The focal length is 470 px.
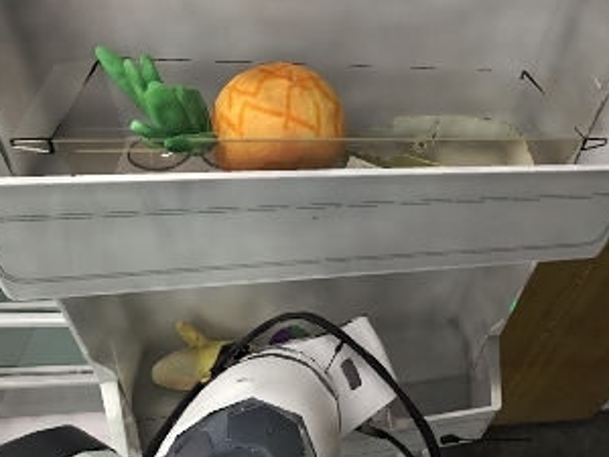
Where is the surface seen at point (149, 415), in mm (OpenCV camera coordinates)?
(-172, 214, 587)

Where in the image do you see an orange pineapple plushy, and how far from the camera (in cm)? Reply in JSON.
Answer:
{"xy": [256, 98], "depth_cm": 28.2}

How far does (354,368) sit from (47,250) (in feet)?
0.664

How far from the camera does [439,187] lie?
25.9 cm

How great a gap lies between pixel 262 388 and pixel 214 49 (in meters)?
0.264

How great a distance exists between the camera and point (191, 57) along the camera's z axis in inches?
14.77

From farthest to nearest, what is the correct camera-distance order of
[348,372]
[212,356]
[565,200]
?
1. [212,356]
2. [348,372]
3. [565,200]

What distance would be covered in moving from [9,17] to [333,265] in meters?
0.271

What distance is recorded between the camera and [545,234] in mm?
297

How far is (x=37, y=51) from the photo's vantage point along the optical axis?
0.365 m

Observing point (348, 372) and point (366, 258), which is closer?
point (366, 258)

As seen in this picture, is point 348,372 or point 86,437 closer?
point 86,437

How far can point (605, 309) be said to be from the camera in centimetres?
89.9

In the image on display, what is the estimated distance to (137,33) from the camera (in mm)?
360

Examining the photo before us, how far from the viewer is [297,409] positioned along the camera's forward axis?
214mm

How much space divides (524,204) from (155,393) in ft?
1.637

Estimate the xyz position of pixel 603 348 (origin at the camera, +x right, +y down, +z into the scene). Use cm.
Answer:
(70.5, 28.2, 101.5)

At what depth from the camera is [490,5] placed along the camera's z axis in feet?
1.157
